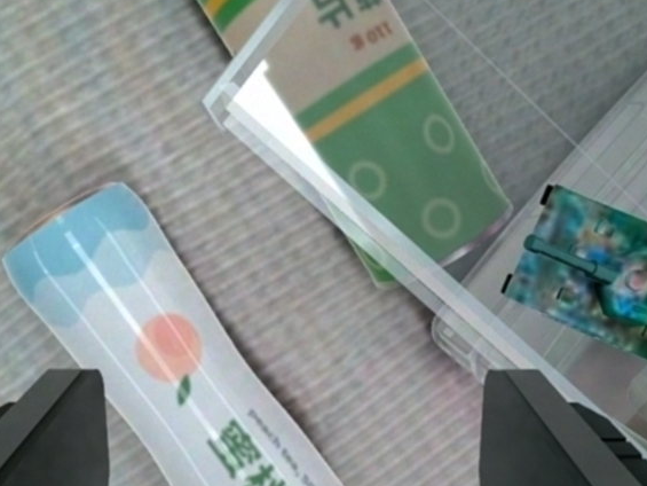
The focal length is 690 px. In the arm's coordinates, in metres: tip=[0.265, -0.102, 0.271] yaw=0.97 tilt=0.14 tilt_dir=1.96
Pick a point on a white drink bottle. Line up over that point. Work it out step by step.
White drink bottle: pixel (117, 318)
Spot straight below the gripper: (263, 260)
Offset right in the image ≈ -0.058 m
Offset up in the image ≈ -0.014 m
Image right, in the arm's axes = (cos(yaw), sin(yaw)) = (cos(0.97), sin(0.97)) = (0.565, 0.825)
Image up, in the arm's axes = (-sin(yaw), cos(yaw)) = (-0.825, 0.565)
Move = offset right × image right + offset up × image up = -0.058 × (0.565, 0.825) + (-0.014) × (-0.825, 0.565) = (-0.021, -0.056) m
New position = tip + move = (0.265, -0.102) + (-0.021, -0.056) = (0.244, -0.158) m
Length of the move = √((-0.021)² + (-0.056)²) = 0.060 m
Lined up already (within 0.02 m)? 0.060 ≥ 0.02, so no
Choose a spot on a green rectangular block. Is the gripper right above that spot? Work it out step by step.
Green rectangular block: pixel (592, 292)
Spot straight below the gripper: (263, 260)
Offset right in the image ≈ 0.084 m
Offset up in the image ≈ 0.008 m (measured in the arm's xy plane; from this camera angle, the point appears below the landing spot)
Image right, in the arm's axes = (cos(yaw), sin(yaw)) = (cos(0.97), sin(0.97)) = (0.565, 0.825)
Image up, in the arm's axes = (-sin(yaw), cos(yaw)) = (-0.825, 0.565)
Move = offset right × image right + offset up × image up = 0.084 × (0.565, 0.825) + 0.008 × (-0.825, 0.565) = (0.041, 0.074) m
New position = tip + move = (0.265, -0.102) + (0.041, 0.074) = (0.306, -0.028) m
Length of the move = √(0.041² + 0.074²) = 0.085 m
Lined up (within 0.02 m)? 0.085 ≥ 0.02, so no
